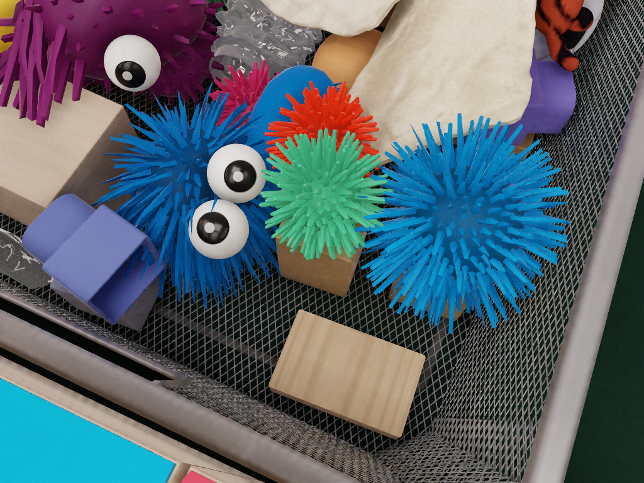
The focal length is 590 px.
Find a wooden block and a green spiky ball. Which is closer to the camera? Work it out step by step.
Wooden block: at (369, 386), depth ≈ 22.7 cm
Green spiky ball: at (318, 182), depth ≈ 19.0 cm
Depths: 19.0 < 22.7
Answer: green spiky ball
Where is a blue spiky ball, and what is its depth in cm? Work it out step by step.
Position in the image: (474, 189)
Endpoints: (433, 323), (492, 129)
Size in pixels = sqrt((492 - 433)^2 + (323 - 129)^2) = 203 px
Physical size ≈ 6.6 cm
Depth = focal length * physical size / size in pixels = 590 * 6.6 / 203 = 19.2 cm
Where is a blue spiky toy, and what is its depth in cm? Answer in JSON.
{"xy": [175, 173], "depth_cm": 21.1}
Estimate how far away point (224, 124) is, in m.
0.223
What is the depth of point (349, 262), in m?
0.213
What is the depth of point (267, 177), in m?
0.190
